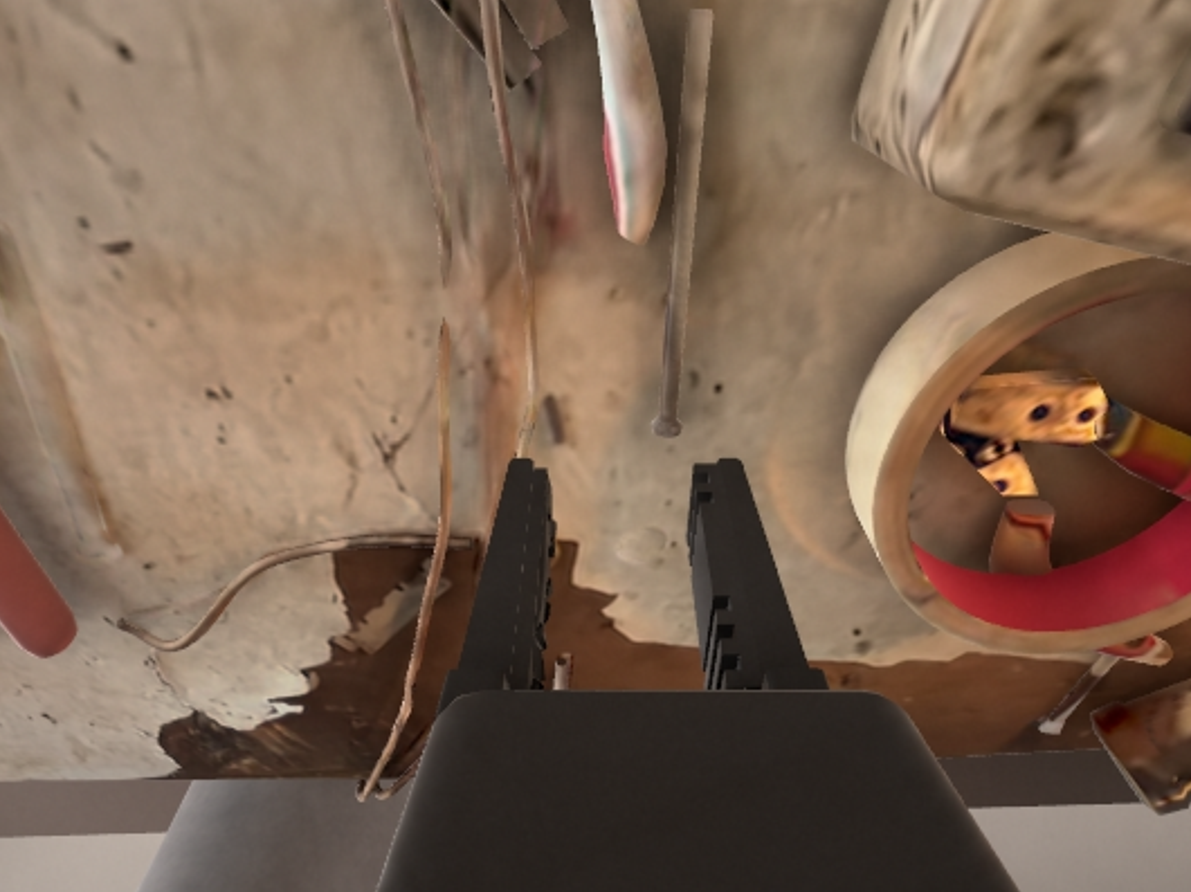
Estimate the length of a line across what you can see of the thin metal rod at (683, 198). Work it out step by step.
Physical size ≈ 8.2 cm
Edge pixels: (666, 437), (698, 9)
Apparent size = √((698 − 666)² + (437 − 9)²) = 429 px
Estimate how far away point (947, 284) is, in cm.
14.2
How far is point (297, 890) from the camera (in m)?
0.430
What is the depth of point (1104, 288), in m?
0.124
